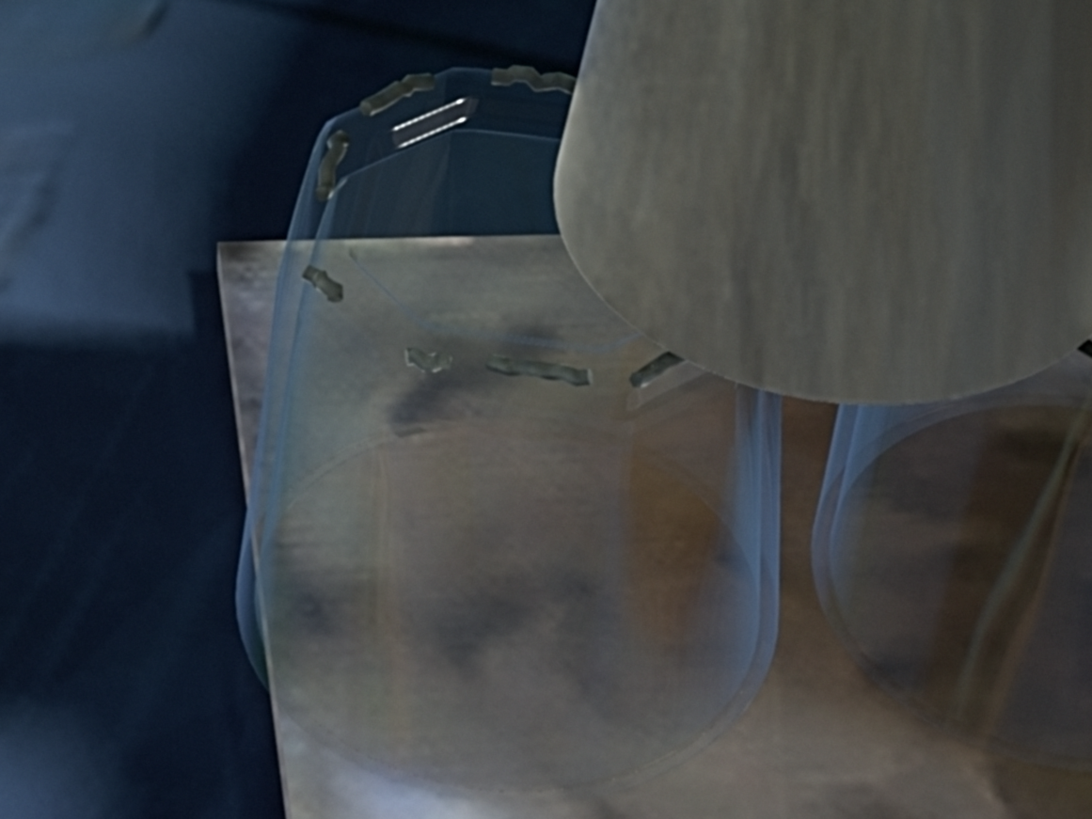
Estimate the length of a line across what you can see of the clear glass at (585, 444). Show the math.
Actual size ≈ 6.6 cm
Edges: (263, 402), (779, 470)
Size in the image = sqrt((779 - 263)^2 + (470 - 402)^2) = 520 px
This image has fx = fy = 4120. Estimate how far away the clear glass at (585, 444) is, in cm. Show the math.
Depth = focal length * actual size / size in the image = 4120 * 6.6 / 520 = 52.3 cm
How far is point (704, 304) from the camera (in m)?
0.49
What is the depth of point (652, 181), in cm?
48.9
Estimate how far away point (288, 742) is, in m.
0.54
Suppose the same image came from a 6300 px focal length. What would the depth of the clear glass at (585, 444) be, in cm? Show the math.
Depth = focal length * actual size / size in the image = 6300 * 6.6 / 520 = 80.0 cm
